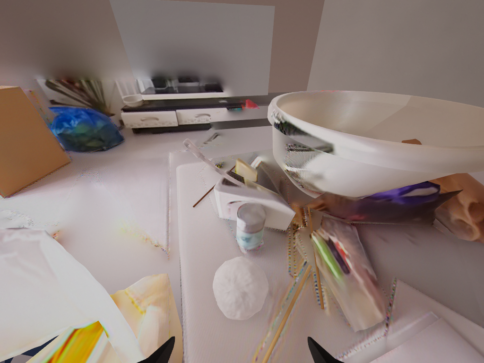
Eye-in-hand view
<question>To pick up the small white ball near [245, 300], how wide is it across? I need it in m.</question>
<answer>The small white ball near [245, 300]: about 0.064 m.</answer>
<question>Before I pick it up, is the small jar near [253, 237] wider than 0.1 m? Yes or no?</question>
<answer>No</answer>
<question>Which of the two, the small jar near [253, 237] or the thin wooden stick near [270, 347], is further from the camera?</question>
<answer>Looks like the small jar.</answer>
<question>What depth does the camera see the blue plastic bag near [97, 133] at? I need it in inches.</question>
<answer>Roughly 58.4 in.</answer>
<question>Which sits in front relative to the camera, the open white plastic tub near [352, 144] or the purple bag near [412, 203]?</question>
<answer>The open white plastic tub, I think.</answer>
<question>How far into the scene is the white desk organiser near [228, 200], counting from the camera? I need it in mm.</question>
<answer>318 mm from the camera.</answer>
